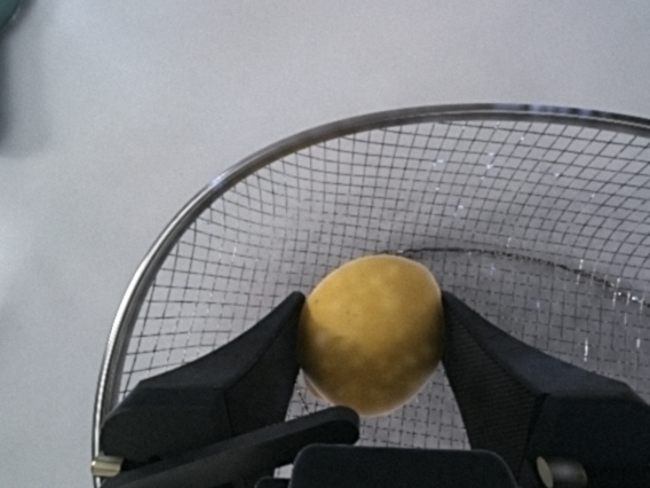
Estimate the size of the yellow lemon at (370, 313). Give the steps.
Real size ≈ 5.6 cm
Endpoints: (370, 255), (370, 416)
Apparent size = 416 - 255 = 161 px
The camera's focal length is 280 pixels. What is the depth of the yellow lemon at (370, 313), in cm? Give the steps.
Depth = focal length * real size / apparent size = 280 * 5.6 / 161 = 9.7 cm
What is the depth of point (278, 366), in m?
0.09
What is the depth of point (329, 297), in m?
0.10
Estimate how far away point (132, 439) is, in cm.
5.3
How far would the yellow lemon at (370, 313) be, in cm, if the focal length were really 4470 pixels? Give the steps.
Depth = focal length * real size / apparent size = 4470 * 5.6 / 161 = 155.5 cm
